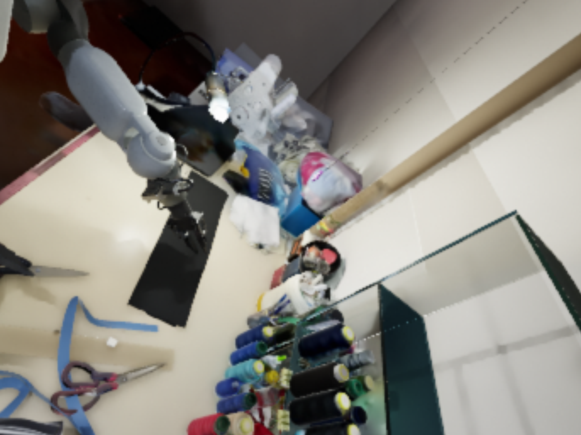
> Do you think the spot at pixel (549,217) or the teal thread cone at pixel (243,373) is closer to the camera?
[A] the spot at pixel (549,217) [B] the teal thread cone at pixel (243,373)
A
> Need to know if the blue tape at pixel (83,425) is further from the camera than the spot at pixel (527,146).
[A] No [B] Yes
A
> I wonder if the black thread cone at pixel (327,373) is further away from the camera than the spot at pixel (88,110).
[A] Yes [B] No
B
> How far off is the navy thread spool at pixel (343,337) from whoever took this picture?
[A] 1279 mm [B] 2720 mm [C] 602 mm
C
